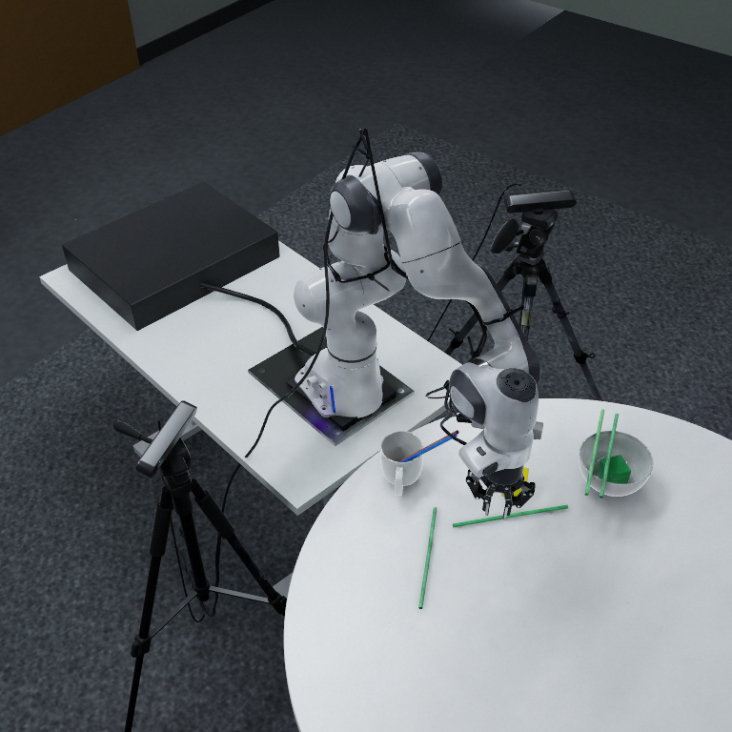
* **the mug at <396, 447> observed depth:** 2.10 m.
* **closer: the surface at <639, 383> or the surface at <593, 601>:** The surface at <593, 601>.
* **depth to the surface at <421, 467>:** 2.06 m.
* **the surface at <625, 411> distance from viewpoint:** 2.25 m.
